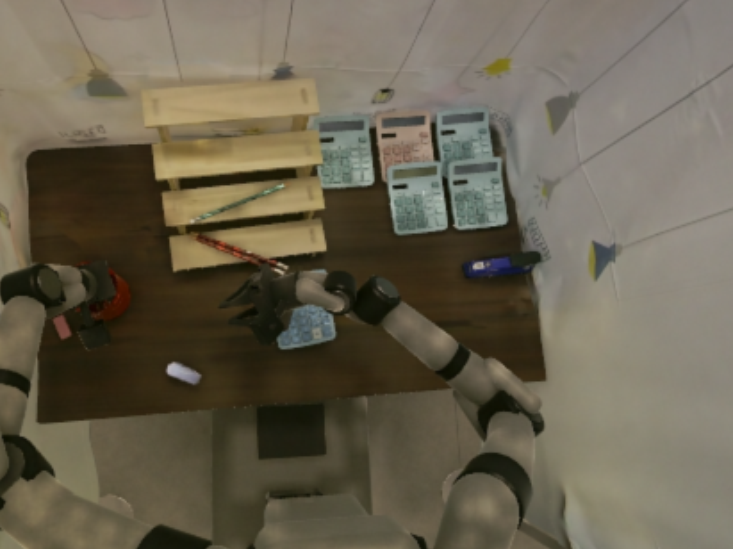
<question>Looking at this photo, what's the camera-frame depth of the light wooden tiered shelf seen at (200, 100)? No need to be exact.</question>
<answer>1.0 m.</answer>
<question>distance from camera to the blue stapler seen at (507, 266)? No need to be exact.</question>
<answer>1.3 m.</answer>
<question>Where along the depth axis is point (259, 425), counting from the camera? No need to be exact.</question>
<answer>1.7 m.</answer>
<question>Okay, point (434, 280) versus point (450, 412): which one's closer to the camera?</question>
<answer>Point (434, 280).</answer>
